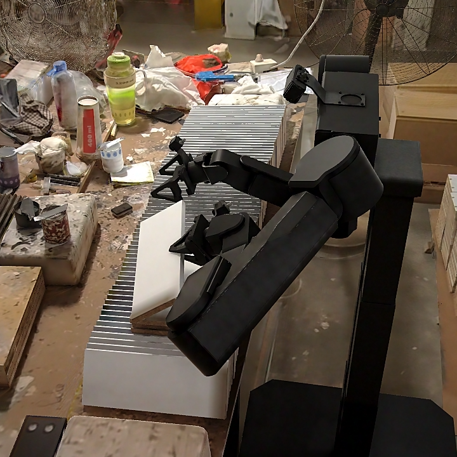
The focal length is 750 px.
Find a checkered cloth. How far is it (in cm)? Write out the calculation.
Location: (33, 125)
Endpoints: (0, 131), (29, 96)
Size in pixels = √((29 − 0)² + (131 − 96)²) = 45 px
Actual size ≈ 15.1 cm
Depth = focal length × actual size ÷ size in pixels = 750 × 15.1 ÷ 45 = 251.7 cm
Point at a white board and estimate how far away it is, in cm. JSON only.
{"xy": [152, 282], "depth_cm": 150.2}
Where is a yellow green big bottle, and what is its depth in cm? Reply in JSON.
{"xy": [119, 99], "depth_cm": 250.8}
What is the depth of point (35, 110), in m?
2.49
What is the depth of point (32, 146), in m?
2.23
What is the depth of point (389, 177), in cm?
143.5
